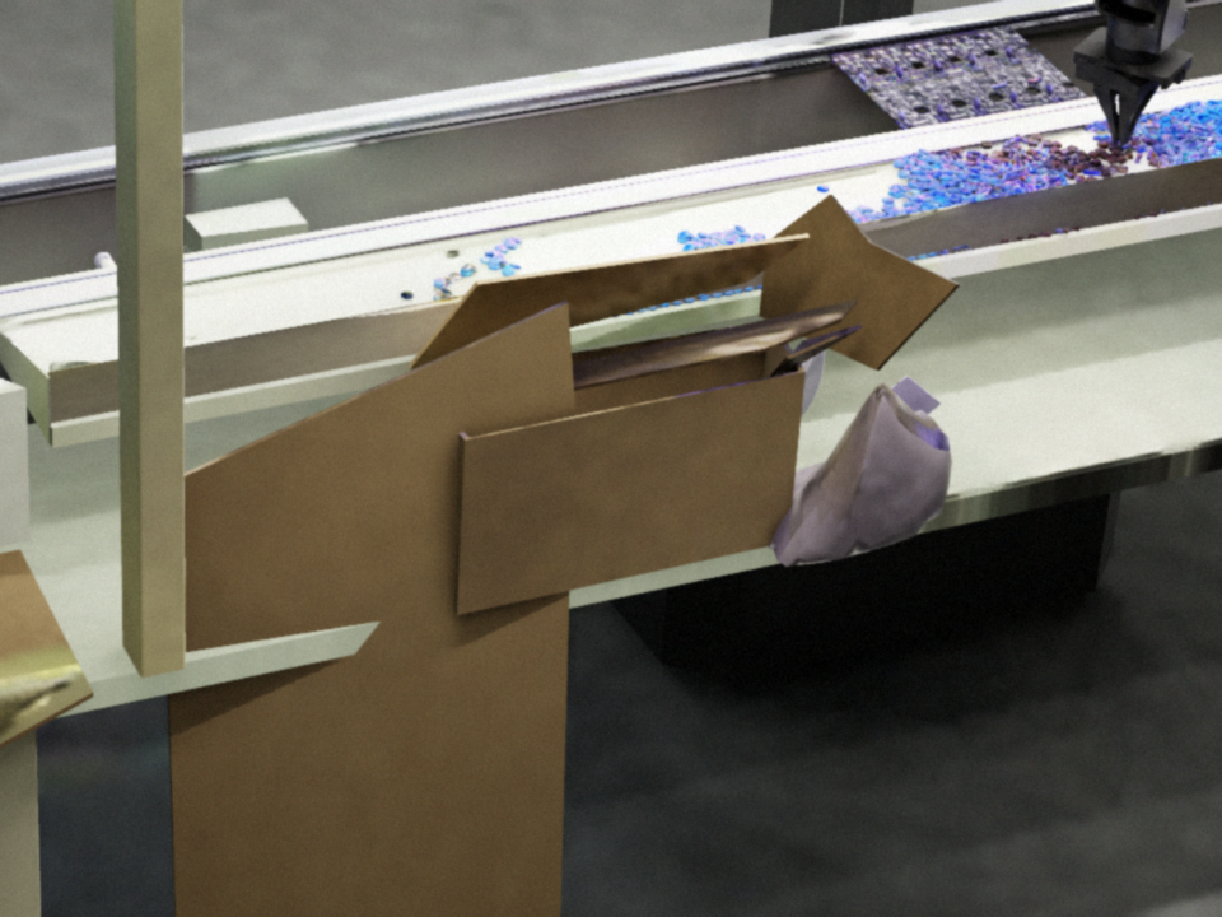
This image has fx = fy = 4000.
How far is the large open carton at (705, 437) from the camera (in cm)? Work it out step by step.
Physical span ≈ 27.7 cm
Endpoints: (661, 254), (733, 553)
Apparent span = √((733 - 661)² + (553 - 254)²) = 308 px
Distance = focal length · physical span / apparent span = 4000 · 27.7 / 308 = 359.7 cm
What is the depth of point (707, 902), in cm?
426.8
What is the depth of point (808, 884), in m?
4.300
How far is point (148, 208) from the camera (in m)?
3.181
